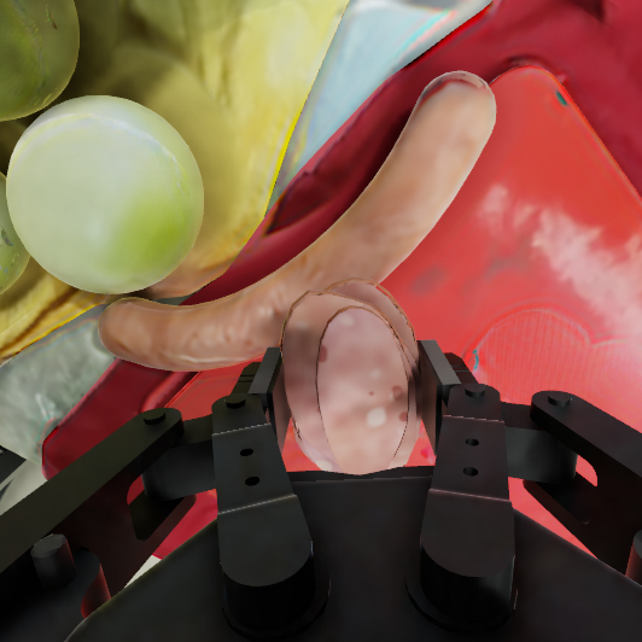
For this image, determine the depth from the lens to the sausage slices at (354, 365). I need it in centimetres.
13.4
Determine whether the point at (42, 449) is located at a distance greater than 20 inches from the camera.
No.
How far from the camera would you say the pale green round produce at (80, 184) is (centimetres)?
15.7
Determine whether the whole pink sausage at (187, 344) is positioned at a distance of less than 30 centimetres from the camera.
Yes.
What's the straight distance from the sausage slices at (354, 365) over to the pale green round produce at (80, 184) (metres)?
0.107
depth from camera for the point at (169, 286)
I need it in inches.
9.2
